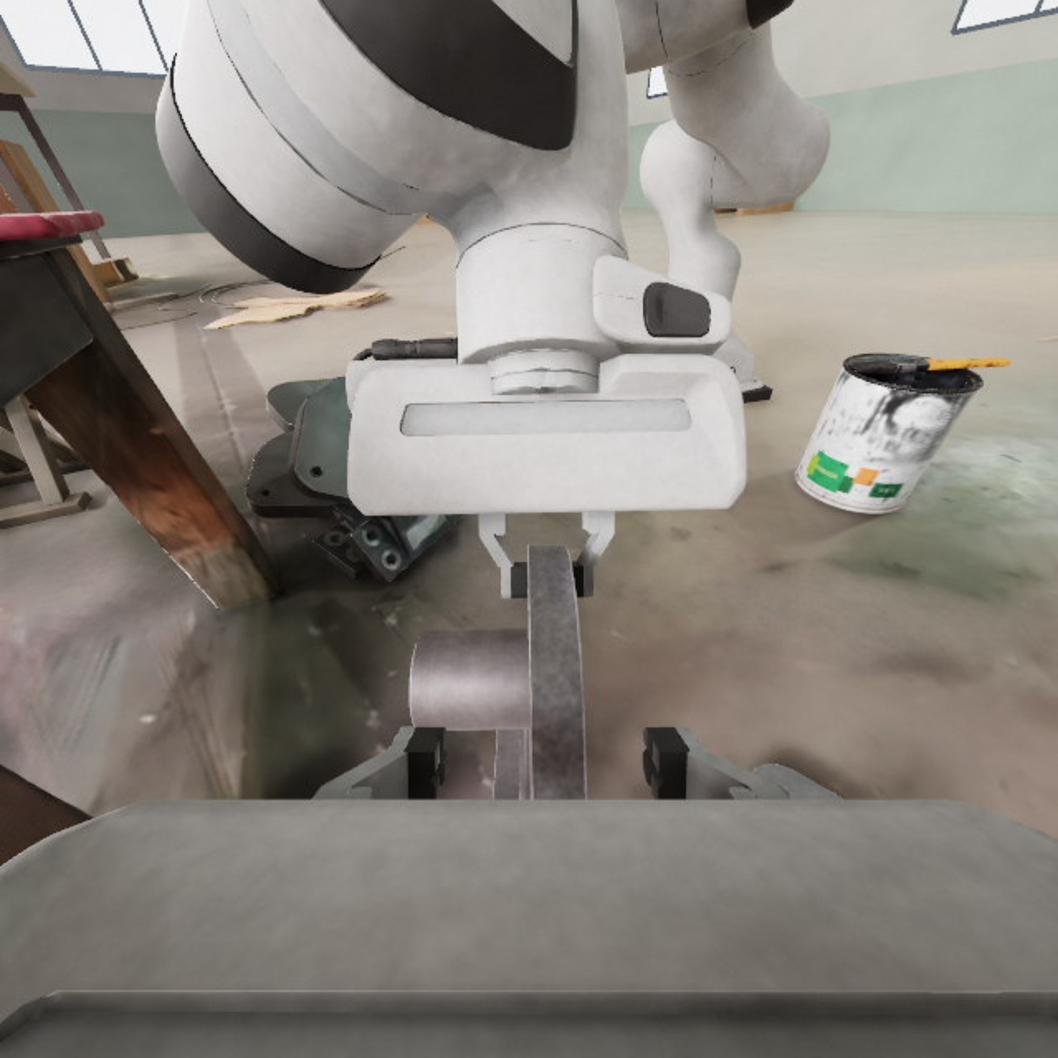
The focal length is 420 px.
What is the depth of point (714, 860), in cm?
7.6
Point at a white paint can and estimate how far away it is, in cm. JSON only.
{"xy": [850, 462], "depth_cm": 49.8}
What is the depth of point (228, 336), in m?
1.284
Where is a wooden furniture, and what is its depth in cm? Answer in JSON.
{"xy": [50, 354], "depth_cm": 21.4}
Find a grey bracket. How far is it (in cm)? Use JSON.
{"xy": [481, 668], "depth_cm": 19.7}
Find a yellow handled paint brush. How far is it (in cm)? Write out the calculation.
Position in the image: (896, 364)
Edges: (848, 365), (1007, 365)
Size in pixels = 1007 - 848 = 159 px
True size ≈ 16.8 cm
Distance = focal length × true size / size in pixels = 420 × 16.8 / 159 = 44.4 cm
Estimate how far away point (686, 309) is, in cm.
18.7
